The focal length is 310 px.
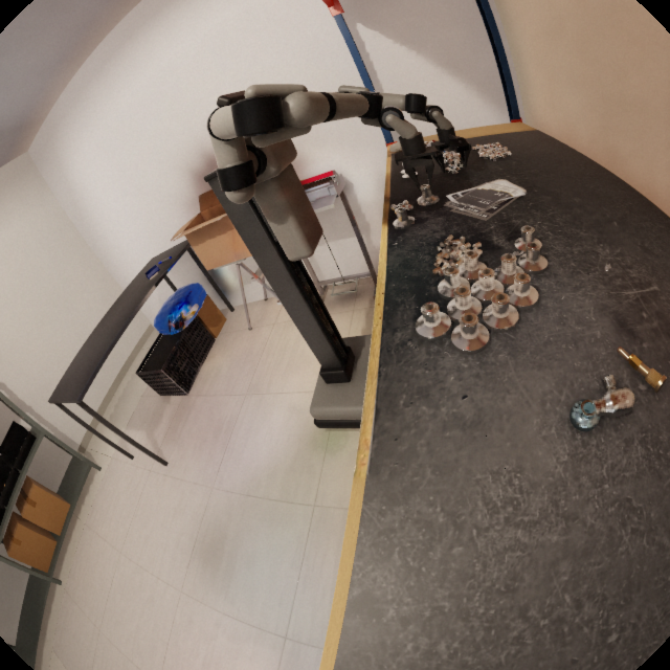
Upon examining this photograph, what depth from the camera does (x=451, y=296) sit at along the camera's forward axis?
47.8cm

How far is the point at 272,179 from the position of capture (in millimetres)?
762

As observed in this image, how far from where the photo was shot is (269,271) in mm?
1047

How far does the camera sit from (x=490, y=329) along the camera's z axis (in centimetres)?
41.2

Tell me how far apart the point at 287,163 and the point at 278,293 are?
480mm

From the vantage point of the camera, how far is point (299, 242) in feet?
2.943

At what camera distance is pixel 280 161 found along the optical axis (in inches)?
28.64

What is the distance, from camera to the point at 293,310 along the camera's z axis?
1168 millimetres

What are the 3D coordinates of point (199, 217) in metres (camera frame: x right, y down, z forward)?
(-0.958, -0.832, 1.945)

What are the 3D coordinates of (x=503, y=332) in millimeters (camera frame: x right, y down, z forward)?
(241, -4, 401)

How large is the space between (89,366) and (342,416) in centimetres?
142.1

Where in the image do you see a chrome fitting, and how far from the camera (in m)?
[532, 262], 0.449 m

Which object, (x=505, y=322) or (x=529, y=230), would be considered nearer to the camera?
(x=505, y=322)

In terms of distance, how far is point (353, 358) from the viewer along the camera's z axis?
4.831 ft

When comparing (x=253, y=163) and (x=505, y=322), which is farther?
(x=253, y=163)

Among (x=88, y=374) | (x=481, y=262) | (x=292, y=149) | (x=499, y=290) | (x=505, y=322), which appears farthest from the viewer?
(x=88, y=374)

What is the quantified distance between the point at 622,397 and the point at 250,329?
2378mm

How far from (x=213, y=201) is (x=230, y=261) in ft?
1.584
